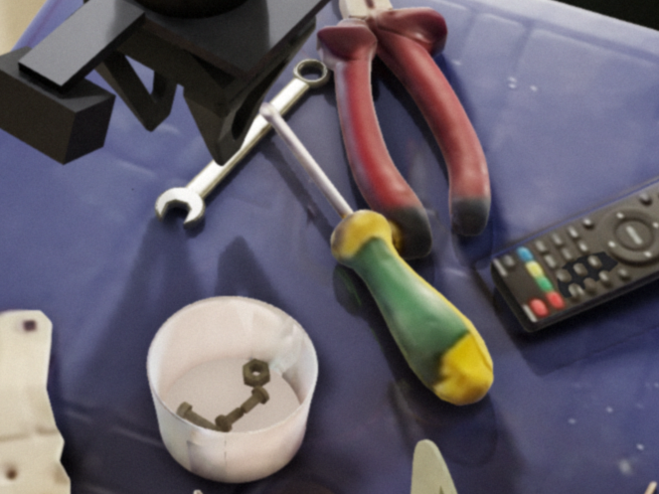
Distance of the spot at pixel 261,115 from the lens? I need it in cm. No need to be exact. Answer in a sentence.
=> The scene depth at the spot at pixel 261,115 is 77 cm.
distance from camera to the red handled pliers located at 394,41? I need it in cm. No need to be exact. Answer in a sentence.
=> From where the picture was taken, the red handled pliers located at 394,41 are about 80 cm away.
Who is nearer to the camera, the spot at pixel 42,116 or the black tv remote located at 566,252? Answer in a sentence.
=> Between the spot at pixel 42,116 and the black tv remote located at 566,252, the one more in the foreground is the spot at pixel 42,116.
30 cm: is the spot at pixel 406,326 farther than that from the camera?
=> Yes
